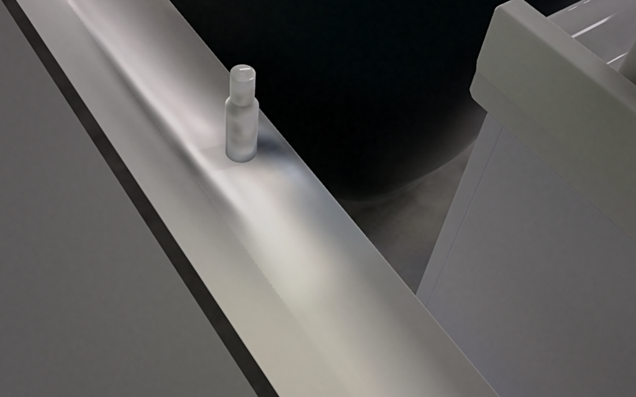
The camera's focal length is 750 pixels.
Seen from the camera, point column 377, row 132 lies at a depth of 113 cm.
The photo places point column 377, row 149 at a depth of 118 cm.
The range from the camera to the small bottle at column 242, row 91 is 79 cm.
